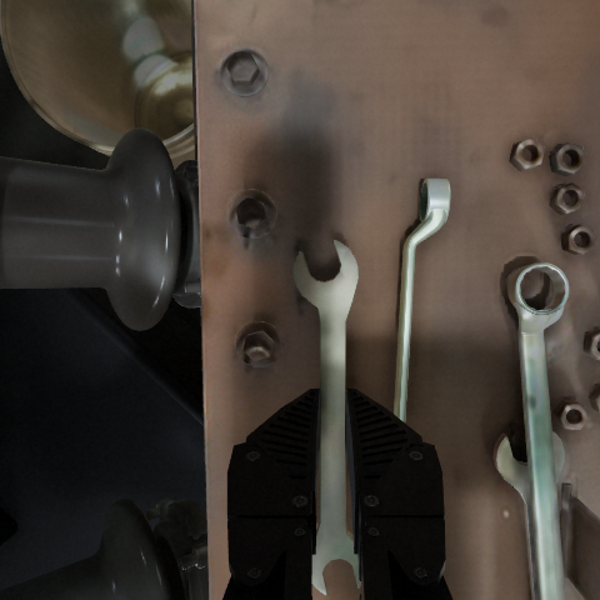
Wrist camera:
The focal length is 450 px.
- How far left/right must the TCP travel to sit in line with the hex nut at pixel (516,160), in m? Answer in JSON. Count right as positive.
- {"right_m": 0.092}
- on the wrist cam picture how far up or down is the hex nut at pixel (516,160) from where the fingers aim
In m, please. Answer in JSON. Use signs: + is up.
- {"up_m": 0.110}
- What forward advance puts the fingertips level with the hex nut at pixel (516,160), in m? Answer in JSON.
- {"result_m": 0.057}
